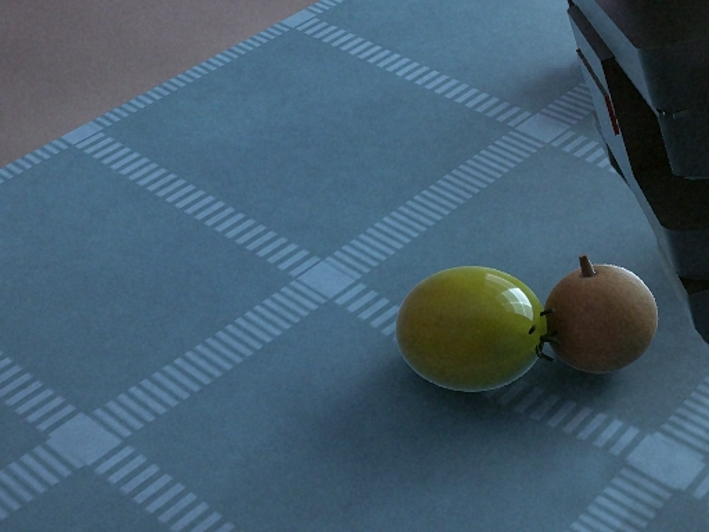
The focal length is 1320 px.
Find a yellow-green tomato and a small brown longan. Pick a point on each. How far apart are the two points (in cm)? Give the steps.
Yellow-green tomato: pixel (481, 351), depth ≈ 29.7 cm
Small brown longan: pixel (597, 335), depth ≈ 30.2 cm
Difference in the image plane ≈ 2.7 cm
Depth difference = 30.2 - 29.7 = 0.5 cm
Total distance = sqrt(difference in the image plane^2 + depth difference^2) = sqrt(2.7^2 + 0.5^2) = 2.7 cm
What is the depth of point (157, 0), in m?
1.739
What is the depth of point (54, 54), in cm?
163.6
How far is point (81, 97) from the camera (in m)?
1.557
